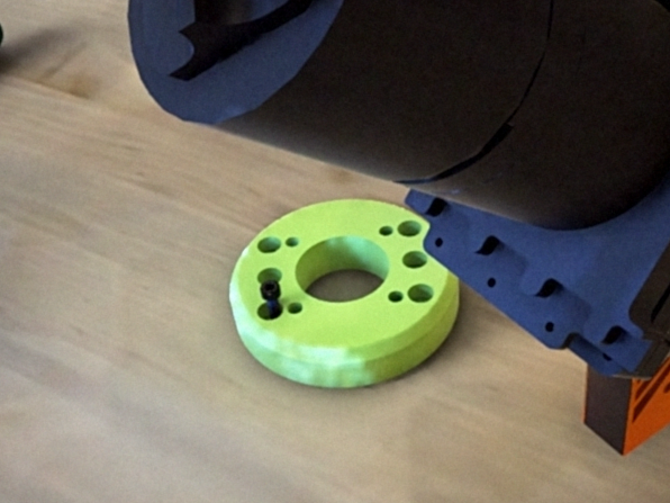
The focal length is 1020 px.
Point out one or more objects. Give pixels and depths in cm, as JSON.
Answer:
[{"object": "lime green round disc", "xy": [333, 334], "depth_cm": 37.6}, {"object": "black screw", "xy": [271, 290], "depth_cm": 38.2}]

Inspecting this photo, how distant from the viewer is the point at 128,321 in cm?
42.0

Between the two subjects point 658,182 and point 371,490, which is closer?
point 658,182

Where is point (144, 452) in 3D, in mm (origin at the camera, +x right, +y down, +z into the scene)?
(-69, 73, 370)

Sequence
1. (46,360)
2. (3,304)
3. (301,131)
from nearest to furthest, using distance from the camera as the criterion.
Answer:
(301,131), (46,360), (3,304)

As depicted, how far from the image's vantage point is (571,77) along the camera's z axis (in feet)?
0.594

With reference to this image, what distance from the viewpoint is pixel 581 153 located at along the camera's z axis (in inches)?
7.65

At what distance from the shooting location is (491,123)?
175 millimetres

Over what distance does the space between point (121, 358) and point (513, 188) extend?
0.808ft

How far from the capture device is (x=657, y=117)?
0.204m

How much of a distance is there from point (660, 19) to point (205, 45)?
10.4 centimetres

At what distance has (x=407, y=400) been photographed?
0.375 m

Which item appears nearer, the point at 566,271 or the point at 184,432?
the point at 566,271

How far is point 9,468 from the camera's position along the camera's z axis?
14.61 inches

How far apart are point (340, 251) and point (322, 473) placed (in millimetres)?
102

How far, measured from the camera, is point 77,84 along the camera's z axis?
1.838 feet

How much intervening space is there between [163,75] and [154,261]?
0.284 metres

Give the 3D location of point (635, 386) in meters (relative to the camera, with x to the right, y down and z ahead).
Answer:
(0.089, 0.040, 0.304)
